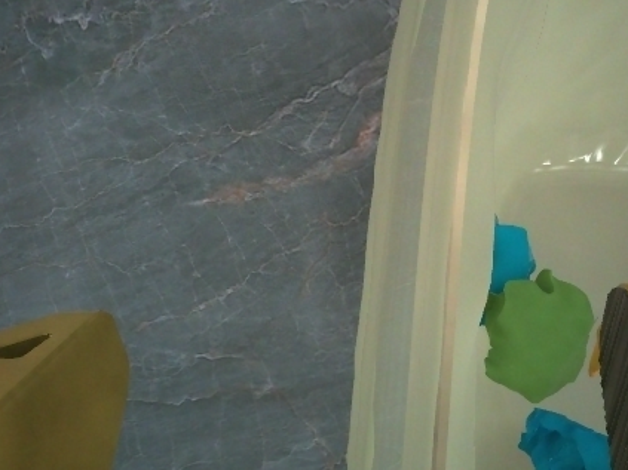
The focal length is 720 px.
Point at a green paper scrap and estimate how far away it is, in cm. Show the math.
Position in the image: (532, 356)
Endpoints: (504, 385), (562, 281)
Size in pixels = sqrt((562 - 504)^2 + (385 - 281)^2) = 119 px
Physical size ≈ 5.3 cm
Distance from the camera = focal length * physical size / size in pixels = 720 * 5.3 / 119 = 32.1 cm
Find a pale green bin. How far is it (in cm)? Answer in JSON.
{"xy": [452, 273], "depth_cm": 7.5}
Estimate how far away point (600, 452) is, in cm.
31.7
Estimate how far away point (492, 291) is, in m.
0.326
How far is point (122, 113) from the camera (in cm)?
37.8
